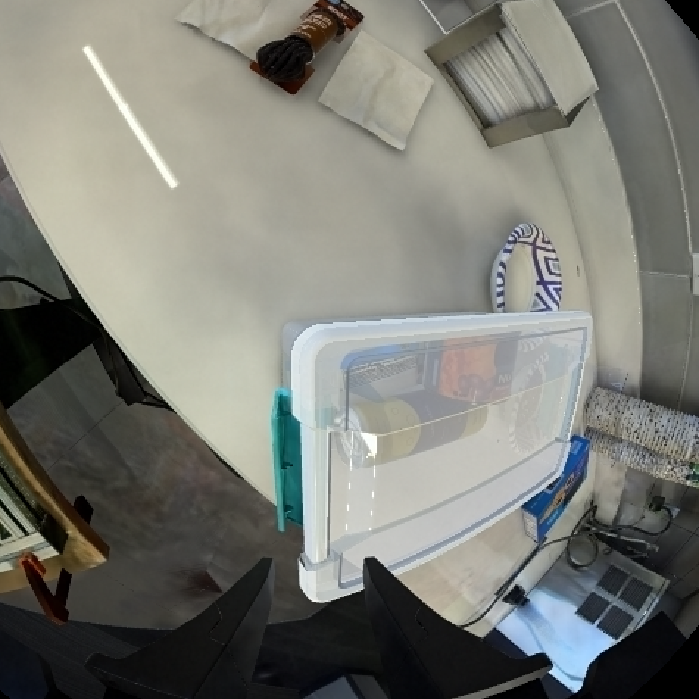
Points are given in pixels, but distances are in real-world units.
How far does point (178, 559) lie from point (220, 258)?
150.3 cm

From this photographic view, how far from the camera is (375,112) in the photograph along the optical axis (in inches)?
9.67

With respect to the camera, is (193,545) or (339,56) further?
(193,545)

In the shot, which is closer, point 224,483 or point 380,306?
point 380,306

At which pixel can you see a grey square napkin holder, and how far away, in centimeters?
(456,37), 21.6 centimeters

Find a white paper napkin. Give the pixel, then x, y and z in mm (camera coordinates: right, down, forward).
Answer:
(259, 5), at (-71, -306, 170)

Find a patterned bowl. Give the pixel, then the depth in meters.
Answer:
(531, 286), 0.391 meters

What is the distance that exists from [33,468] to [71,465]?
967mm

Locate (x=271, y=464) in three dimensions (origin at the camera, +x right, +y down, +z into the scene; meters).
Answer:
(-0.067, 0.102, 0.273)

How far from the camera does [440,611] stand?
1.705 ft

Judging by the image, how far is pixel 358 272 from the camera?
0.896 ft

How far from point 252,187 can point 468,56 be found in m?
0.277

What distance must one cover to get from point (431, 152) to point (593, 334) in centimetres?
50.8

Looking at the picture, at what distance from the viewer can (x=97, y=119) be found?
0.148m

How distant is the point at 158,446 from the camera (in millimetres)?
1009

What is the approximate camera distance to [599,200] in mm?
367

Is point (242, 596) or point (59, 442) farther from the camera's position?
point (59, 442)

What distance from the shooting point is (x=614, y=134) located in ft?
0.936

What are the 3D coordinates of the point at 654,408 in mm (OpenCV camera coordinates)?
(606, 124, 453)

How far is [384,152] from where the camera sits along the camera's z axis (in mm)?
261
